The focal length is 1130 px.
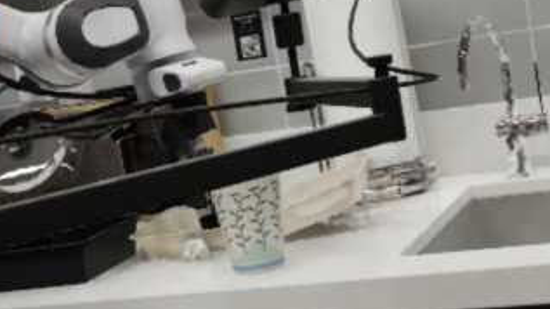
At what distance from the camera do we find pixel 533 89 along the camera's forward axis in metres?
1.663

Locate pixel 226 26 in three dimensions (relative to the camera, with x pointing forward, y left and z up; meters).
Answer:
(1.823, 0.078, 0.205)

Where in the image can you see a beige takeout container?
(318, 207)

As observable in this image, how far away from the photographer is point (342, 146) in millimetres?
885

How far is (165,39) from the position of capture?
1.391 meters

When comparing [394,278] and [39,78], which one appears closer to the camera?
[394,278]

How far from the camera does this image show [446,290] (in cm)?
111.6

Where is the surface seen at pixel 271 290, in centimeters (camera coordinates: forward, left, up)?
(118.6, 0.3, -14.3)

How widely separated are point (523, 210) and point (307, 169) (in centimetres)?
37.1

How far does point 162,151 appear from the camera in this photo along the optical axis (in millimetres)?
1778

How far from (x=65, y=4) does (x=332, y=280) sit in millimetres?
469

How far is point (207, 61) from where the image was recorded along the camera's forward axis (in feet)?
4.547

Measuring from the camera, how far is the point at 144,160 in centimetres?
178.0

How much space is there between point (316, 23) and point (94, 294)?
52.3 cm

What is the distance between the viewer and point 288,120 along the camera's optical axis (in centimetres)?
181.1

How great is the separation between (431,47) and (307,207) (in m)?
0.439
